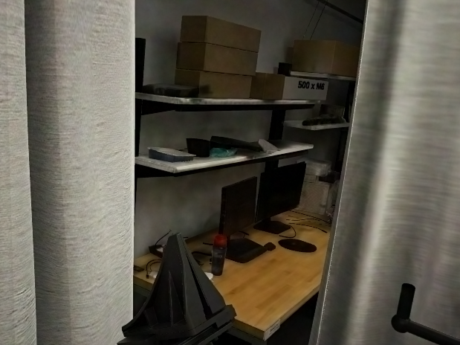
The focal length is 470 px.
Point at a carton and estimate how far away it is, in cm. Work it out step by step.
Pixel: (202, 77)
Edges: (211, 98), (213, 72)
Size in pixels = √((213 - 211)² + (98 - 72)²) = 26 px
Physical size ≈ 13.2 cm
Depth = focal length · physical size / size in pixels = 470 · 13.2 / 26 = 238.6 cm
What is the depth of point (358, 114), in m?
1.65
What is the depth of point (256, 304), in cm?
226.6
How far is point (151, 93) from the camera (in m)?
2.28
